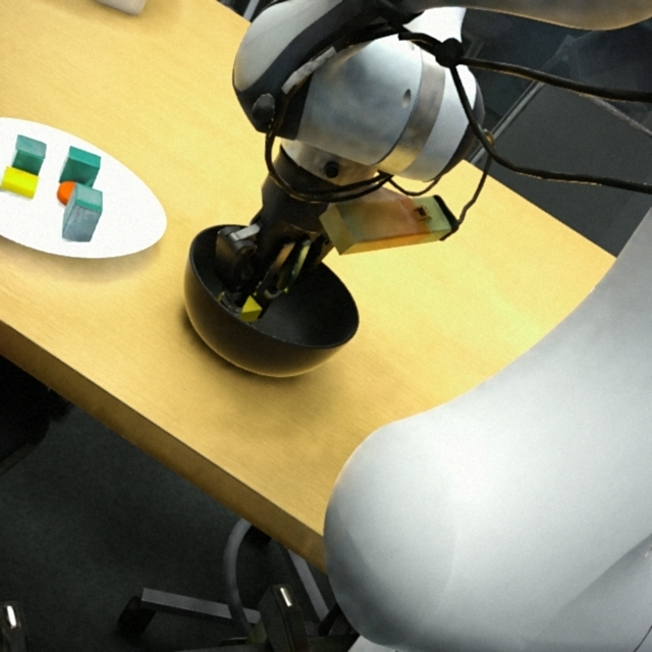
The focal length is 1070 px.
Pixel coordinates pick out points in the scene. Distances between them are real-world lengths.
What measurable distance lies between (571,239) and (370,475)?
1224mm

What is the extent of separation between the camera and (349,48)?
684mm

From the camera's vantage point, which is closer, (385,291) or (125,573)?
(385,291)

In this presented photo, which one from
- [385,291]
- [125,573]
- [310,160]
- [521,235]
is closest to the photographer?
[310,160]

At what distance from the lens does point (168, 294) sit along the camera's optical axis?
100.9 cm

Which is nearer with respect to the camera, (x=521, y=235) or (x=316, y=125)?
(x=316, y=125)

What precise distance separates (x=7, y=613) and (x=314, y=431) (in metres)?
0.319

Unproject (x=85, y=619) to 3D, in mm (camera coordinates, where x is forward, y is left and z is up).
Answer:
(1928, 433, -528)

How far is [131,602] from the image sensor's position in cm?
193.2

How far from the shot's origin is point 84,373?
34.26 inches

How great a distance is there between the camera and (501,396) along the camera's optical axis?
44.5 cm

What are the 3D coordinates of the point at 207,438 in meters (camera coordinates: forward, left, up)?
(0.880, 0.097, -0.092)

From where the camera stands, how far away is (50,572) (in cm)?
197.2

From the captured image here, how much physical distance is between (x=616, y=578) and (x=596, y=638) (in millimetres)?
33

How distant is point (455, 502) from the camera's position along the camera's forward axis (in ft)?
1.364

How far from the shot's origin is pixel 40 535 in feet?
6.642

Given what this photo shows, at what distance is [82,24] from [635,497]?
1.146m
